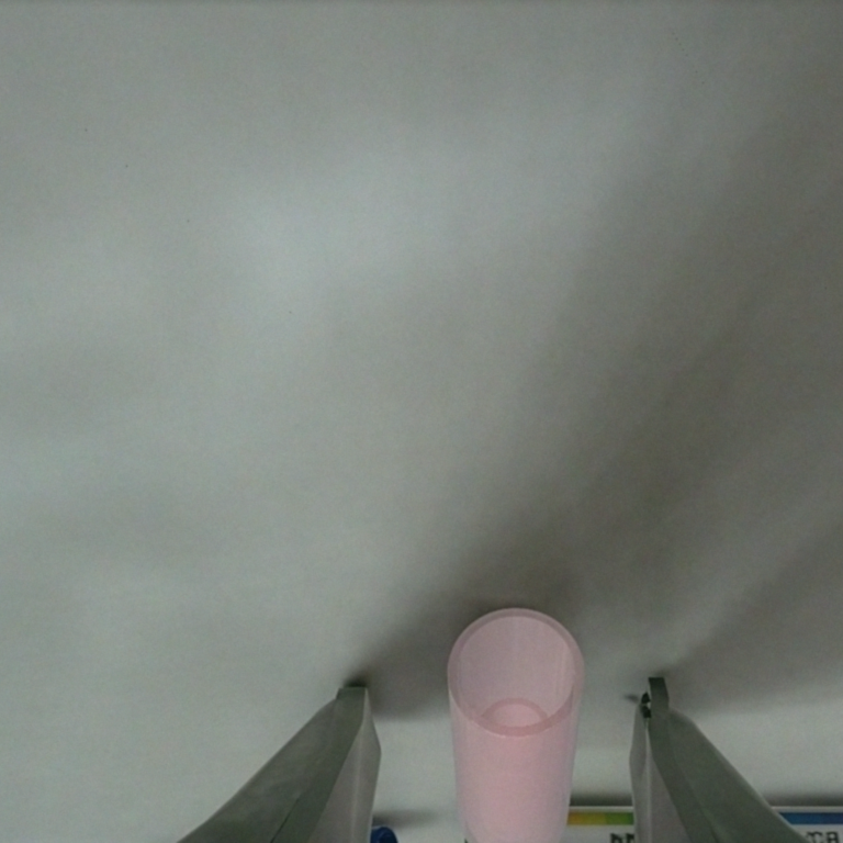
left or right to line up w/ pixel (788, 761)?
right
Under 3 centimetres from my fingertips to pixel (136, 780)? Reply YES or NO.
NO
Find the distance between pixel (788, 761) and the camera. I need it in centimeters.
approx. 13.3 centimetres
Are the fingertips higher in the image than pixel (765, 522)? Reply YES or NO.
NO
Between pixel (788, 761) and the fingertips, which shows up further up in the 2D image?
the fingertips
